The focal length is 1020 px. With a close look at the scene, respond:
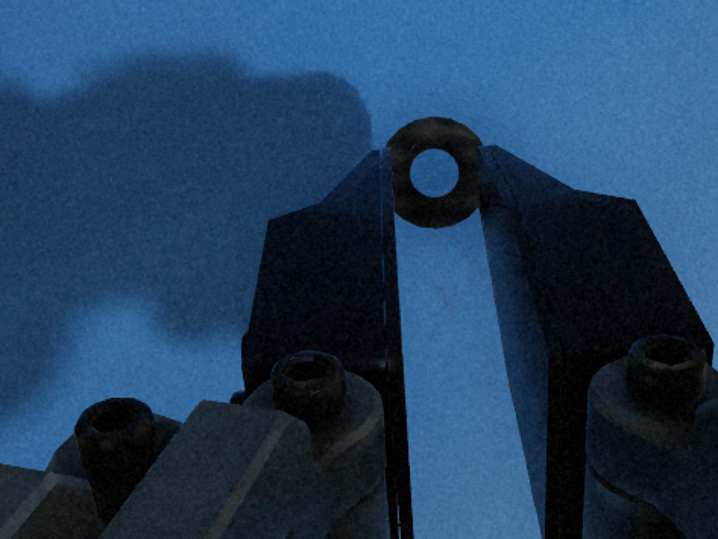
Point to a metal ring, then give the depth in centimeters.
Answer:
(436, 137), 13.2 centimeters

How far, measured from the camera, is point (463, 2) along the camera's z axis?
0.539ft

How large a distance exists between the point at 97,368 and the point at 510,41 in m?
0.085

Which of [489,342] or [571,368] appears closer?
[571,368]

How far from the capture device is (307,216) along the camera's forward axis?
0.101 metres

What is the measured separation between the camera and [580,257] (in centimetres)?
9.0

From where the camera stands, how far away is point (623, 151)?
0.163m

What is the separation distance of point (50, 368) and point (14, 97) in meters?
0.045

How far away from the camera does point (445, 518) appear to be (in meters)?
0.163

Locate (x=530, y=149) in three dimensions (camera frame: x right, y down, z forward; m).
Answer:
(0.028, -0.019, 0.164)

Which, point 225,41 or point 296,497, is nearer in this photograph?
point 296,497

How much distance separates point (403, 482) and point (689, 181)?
98mm

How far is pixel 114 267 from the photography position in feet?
0.543

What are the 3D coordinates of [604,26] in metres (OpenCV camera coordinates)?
(0.039, -0.039, 0.164)

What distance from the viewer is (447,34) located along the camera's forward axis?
16.4 cm

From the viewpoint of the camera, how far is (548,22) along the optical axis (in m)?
0.164
